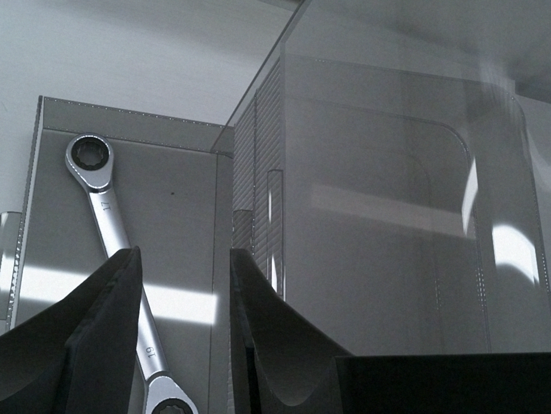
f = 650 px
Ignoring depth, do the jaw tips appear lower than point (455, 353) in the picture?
No
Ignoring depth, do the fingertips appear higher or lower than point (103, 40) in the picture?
Lower
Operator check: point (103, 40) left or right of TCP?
Left
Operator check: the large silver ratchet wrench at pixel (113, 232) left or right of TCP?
Left
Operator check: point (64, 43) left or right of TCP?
Left
